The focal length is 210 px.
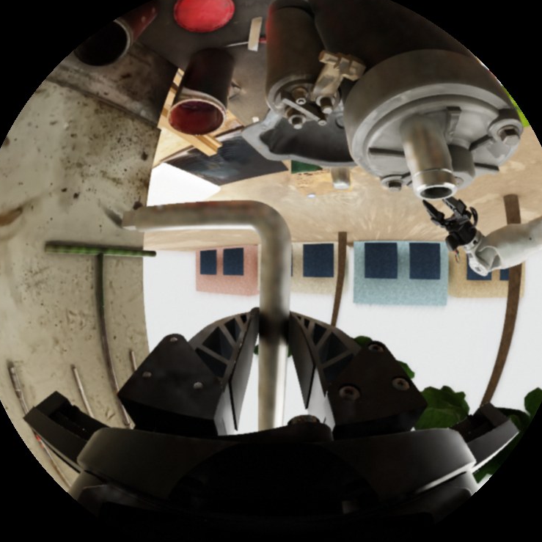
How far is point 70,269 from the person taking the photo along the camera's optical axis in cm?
17.2

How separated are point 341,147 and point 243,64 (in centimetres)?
33.0

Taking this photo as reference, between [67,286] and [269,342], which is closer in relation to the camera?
[269,342]

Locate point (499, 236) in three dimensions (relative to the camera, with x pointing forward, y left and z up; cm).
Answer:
(29.8, -61.3, 9.6)

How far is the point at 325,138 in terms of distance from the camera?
0.46 meters

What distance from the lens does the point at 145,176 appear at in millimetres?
268

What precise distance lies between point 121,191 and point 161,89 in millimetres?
247

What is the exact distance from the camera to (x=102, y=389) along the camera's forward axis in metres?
0.19

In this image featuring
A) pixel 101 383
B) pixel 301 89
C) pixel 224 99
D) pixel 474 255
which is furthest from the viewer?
pixel 474 255

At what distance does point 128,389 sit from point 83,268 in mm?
264

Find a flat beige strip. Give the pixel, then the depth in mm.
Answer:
(251, 45), 231 mm

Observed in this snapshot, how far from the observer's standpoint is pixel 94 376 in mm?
187

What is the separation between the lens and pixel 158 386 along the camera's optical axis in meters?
0.04

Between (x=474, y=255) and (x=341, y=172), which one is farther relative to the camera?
(x=341, y=172)

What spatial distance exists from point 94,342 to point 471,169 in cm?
41.5

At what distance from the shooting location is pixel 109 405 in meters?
0.20

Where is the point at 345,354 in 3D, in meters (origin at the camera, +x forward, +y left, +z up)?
(0.065, -0.026, -0.029)

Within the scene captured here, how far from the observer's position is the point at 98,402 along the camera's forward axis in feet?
0.60
